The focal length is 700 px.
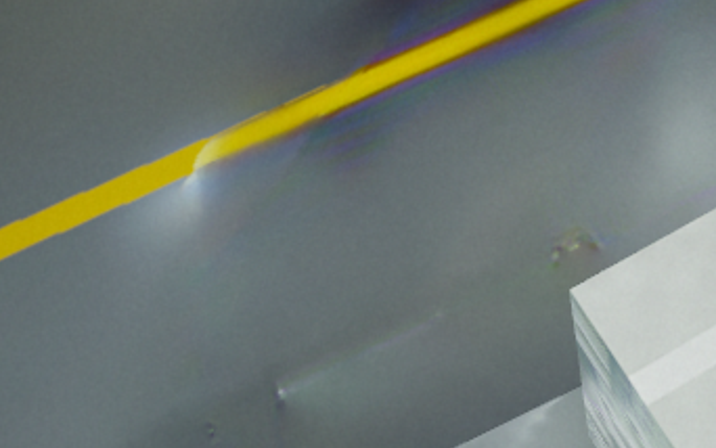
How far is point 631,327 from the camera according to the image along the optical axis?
0.235 metres

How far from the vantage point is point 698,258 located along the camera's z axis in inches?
9.42

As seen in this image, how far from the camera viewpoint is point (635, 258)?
0.816 ft

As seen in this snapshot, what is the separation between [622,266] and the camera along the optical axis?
24.9cm

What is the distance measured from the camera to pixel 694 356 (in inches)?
8.72
